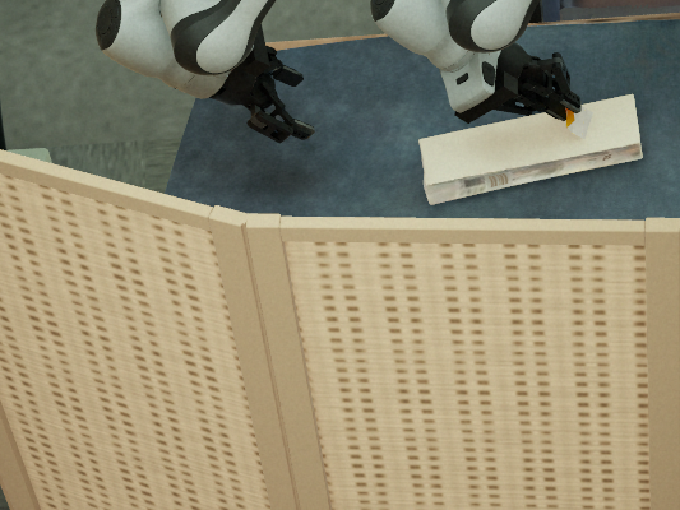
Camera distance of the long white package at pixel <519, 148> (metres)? 4.05 m.
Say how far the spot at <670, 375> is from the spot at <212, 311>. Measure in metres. 0.47 m.
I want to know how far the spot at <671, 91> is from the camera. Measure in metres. 4.13 m.
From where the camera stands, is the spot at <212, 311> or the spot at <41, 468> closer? The spot at <212, 311>.
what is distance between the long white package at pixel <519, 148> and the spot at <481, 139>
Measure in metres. 0.05 m.
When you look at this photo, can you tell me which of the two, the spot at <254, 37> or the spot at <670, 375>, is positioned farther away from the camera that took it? The spot at <254, 37>.
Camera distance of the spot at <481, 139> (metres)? 4.06 m.
